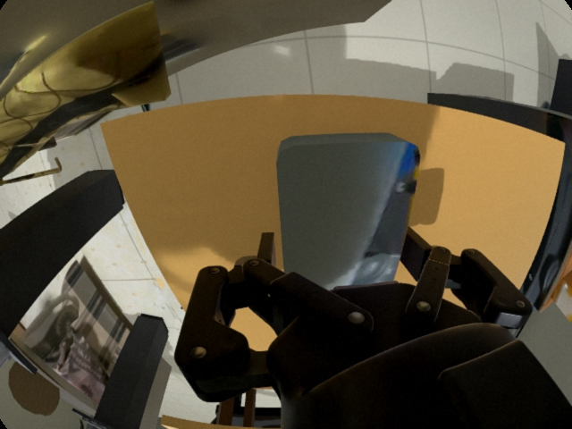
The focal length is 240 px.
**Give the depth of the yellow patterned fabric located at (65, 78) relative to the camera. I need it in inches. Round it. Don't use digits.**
Four inches.

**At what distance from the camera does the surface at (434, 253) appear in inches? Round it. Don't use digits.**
Four inches.

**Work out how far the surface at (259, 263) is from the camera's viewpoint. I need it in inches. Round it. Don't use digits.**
Four inches.

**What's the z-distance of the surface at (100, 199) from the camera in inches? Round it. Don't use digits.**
Nineteen inches.

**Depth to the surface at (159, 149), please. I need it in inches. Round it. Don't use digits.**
Five inches.

